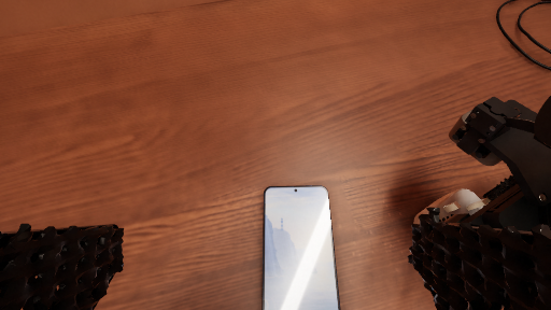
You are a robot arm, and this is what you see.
How far does the camera sit from the phone @ (299,241)?
267 millimetres.
Along the viewing direction, how far away is point (26,40)?
412 millimetres.
Camera-to-point (72,70) range?
384 millimetres.
Point (182,131) — depth?
336 millimetres.
